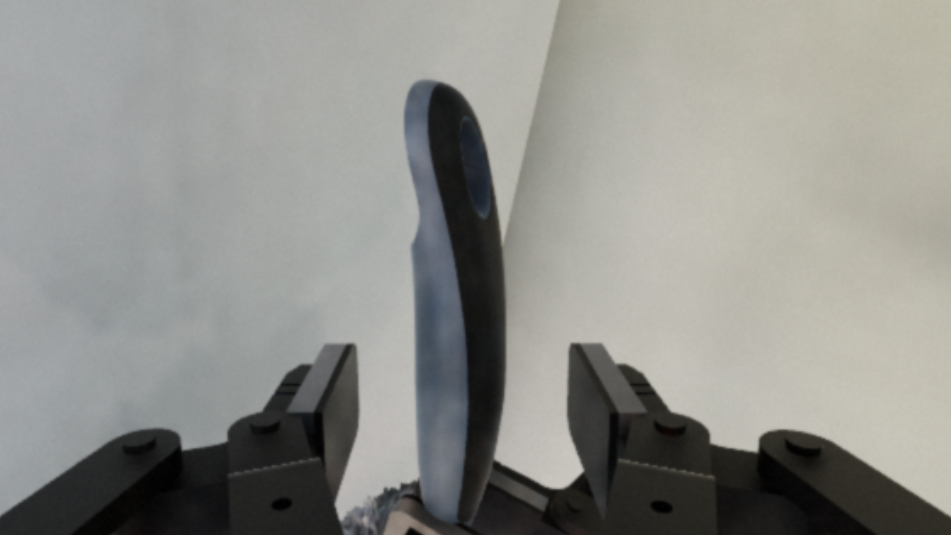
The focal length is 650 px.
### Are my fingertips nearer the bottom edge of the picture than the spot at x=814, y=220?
Yes.

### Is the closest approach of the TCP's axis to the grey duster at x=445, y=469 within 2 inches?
Yes

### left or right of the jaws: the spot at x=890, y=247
The spot at x=890, y=247? right.

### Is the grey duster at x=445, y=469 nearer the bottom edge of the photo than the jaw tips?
Yes.

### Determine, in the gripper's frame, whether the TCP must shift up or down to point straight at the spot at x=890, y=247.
The gripper should go down.

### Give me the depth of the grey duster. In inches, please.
6.5 inches or so.

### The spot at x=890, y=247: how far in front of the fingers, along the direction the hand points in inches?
Approx. 8.9 inches.

